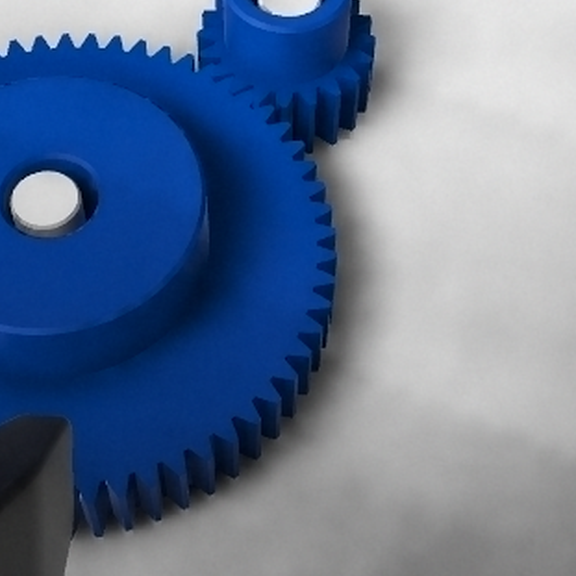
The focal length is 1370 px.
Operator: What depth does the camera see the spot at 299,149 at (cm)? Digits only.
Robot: 16.3
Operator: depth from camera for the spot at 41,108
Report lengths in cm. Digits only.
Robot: 15.3
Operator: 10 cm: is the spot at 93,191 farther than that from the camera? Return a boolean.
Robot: true
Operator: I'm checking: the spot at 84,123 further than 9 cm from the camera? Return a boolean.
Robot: true
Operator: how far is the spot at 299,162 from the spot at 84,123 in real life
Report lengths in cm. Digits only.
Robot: 2.6
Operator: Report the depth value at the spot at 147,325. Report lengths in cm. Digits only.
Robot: 14.6
